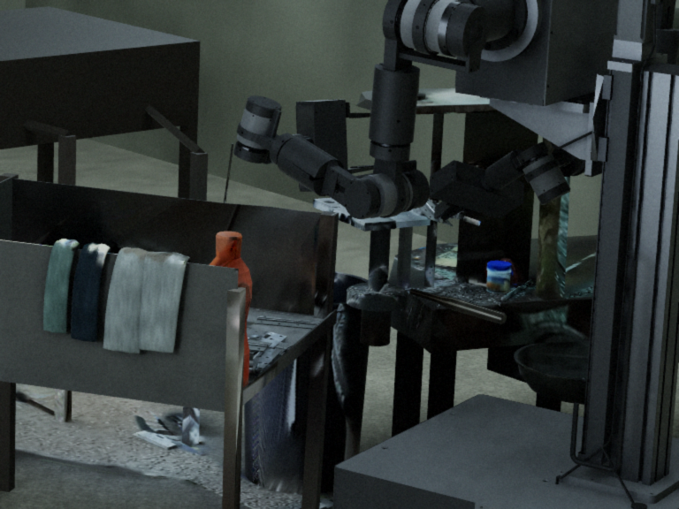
nearer of the metal handle near (466, 308) and the grey rag near (129, 311) = The grey rag
nearer to lens (the dark rag near (94, 268) / the surface at (87, 125)) = The dark rag near (94, 268)
measured depth of the green rag near (55, 284) = 13 feet
